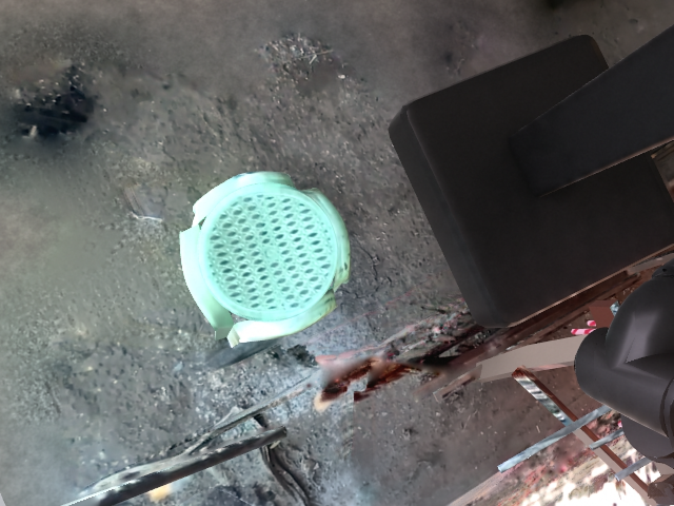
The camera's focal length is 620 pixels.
the green plastic seat at (248,257) z-depth ... 119.7 cm.
the drying rack at (524,362) vs the grey rod at (513,460) closest ... The grey rod.
farther of the spot at (257,207) and the spot at (560,433) ... The spot at (257,207).
closer to camera (the spot at (228,254) vs the spot at (587,213)) ... The spot at (228,254).
point-to-point distance the green plastic seat at (248,257)–the grey rod at (513,460) ... 59.3 cm.
depth to the spot at (660,103) ... 102.7 cm.
measured distance the drying rack at (524,362) to the spot at (660,103) ... 58.3 cm.
